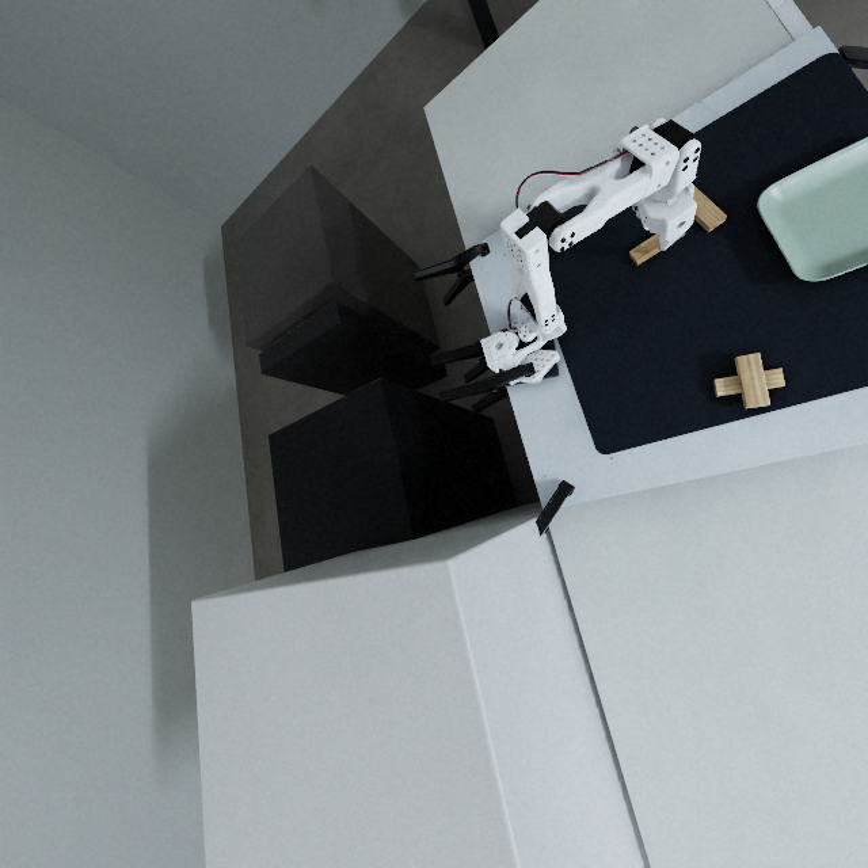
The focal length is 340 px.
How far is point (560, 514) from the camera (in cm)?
53.1
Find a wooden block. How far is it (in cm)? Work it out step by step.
Position in the image: (747, 372)
Edge pixels: (747, 355), (757, 406)
Apparent size = √((757 - 747)² + (406 - 355)²) = 52 px
Actual size ≈ 6.4 cm
Depth = focal length · actual size / apparent size = 340 · 6.4 / 52 = 41.8 cm
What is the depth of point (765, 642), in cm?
40.3
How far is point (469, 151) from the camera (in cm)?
67.9
